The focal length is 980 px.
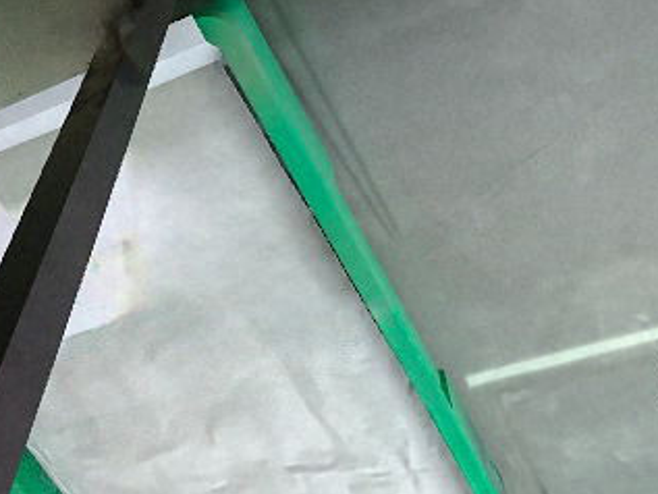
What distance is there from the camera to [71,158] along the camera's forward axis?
0.362 m

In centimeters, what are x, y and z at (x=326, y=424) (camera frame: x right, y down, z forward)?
(-0.3, 13.3, 75.8)

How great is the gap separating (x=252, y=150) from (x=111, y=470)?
1.127 feet

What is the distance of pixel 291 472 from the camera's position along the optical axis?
2.622 ft

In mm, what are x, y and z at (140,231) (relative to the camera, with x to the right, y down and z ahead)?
(-126, -10, 647)

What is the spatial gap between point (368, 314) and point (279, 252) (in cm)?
7.9

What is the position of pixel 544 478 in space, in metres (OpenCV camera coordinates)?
(0.181, 0.197, 0.886)

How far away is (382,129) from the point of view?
26.18 inches

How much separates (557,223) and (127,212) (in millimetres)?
300

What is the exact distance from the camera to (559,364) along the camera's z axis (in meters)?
0.799

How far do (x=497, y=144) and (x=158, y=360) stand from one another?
28.6 cm

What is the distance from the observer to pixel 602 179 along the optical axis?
68.7 cm

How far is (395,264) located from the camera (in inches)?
29.11

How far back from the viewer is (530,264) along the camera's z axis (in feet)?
2.415

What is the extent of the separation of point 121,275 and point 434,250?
0.228 metres

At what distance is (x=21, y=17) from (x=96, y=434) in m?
0.413

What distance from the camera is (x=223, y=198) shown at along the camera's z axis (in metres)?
0.627

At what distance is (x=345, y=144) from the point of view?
2.208 ft
